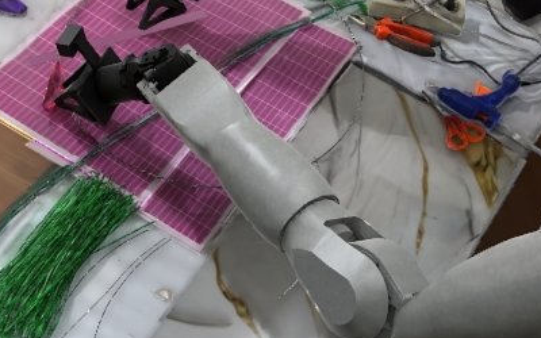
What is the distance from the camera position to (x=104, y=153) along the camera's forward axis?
1.62m

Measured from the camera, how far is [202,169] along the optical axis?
1631 millimetres

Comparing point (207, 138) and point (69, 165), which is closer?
point (207, 138)

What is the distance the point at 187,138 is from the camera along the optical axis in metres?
1.40

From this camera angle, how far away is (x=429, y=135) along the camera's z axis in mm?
1719

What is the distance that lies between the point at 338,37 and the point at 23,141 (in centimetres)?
54.8

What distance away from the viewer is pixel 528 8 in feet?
6.15

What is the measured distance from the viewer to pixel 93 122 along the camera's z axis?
5.211 feet

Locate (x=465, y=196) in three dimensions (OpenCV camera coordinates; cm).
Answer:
(29.0, 4.0, 166.1)

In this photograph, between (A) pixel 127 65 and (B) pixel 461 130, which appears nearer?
(A) pixel 127 65

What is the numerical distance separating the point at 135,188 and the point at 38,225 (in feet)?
0.50

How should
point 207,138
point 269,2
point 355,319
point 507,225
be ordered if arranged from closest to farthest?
point 355,319
point 207,138
point 269,2
point 507,225

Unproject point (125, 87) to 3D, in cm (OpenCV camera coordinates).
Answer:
(-20.3, -11.4, 151.8)

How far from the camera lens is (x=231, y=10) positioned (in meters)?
1.82

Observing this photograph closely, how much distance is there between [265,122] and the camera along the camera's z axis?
5.579 ft

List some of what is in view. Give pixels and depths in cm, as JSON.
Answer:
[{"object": "blue glue gun", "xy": [451, 99], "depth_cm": 174.4}, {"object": "pink grid sheet", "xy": [275, 108], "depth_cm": 171.8}]

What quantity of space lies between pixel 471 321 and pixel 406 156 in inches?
23.09

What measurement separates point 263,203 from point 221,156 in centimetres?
9.4
